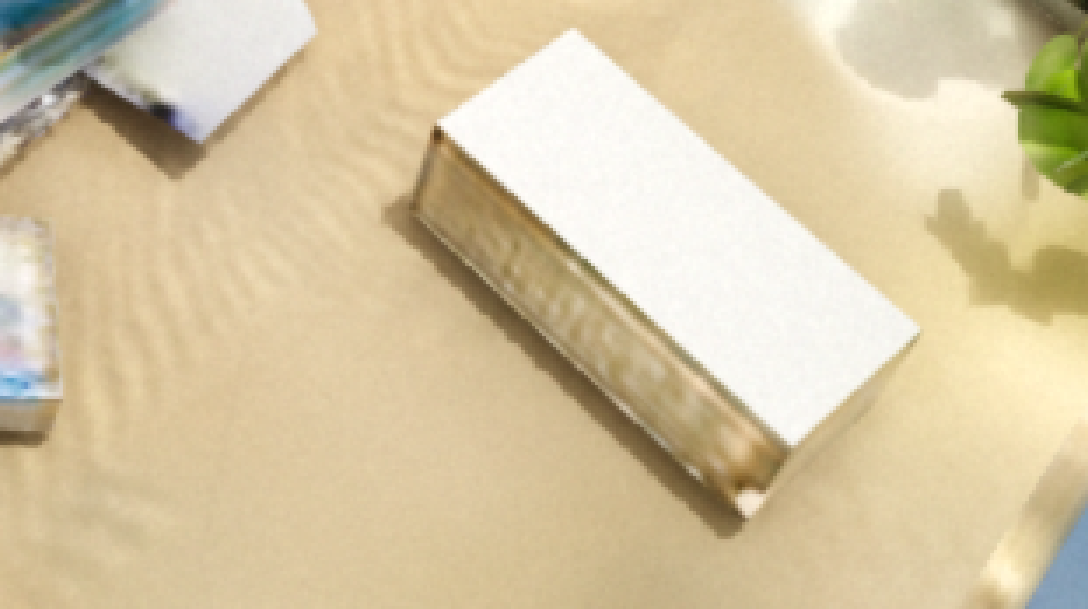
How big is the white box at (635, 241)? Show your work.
Physical span ≈ 16.7 cm
Opposite edges: (479, 95), (840, 433)
Apparent span = sqrt((840 - 479)^2 + (433 - 95)^2) = 495 px
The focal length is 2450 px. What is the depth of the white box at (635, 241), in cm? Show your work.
Depth = focal length * physical span / apparent span = 2450 * 16.7 / 495 = 82.7 cm
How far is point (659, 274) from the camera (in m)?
0.823
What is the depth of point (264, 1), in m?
0.919
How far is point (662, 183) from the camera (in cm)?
84.8
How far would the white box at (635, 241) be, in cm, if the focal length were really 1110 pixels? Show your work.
Depth = focal length * physical span / apparent span = 1110 * 16.7 / 495 = 37.4 cm
